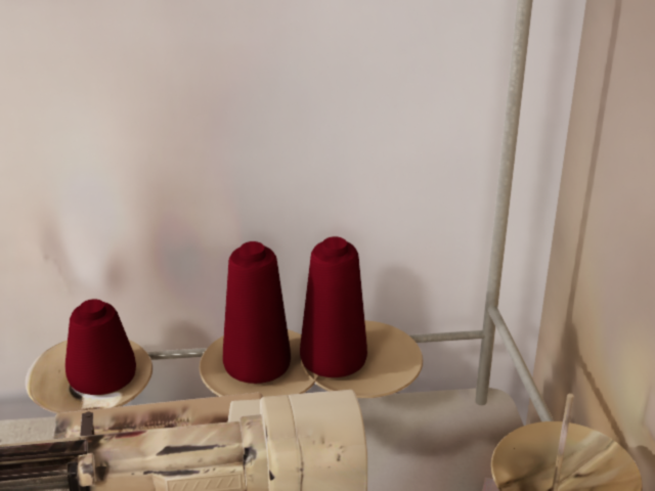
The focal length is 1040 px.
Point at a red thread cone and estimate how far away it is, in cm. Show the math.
Pixel: (265, 347)
Edge pixels: (256, 241), (256, 383)
Size in pixels = 383 - 241 = 142 px
True size ≈ 12.6 cm
Distance from the camera = focal length · true size / size in pixels = 1040 · 12.6 / 142 = 92.3 cm
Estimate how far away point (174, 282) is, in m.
1.004
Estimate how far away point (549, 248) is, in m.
1.030
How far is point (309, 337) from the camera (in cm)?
89.0
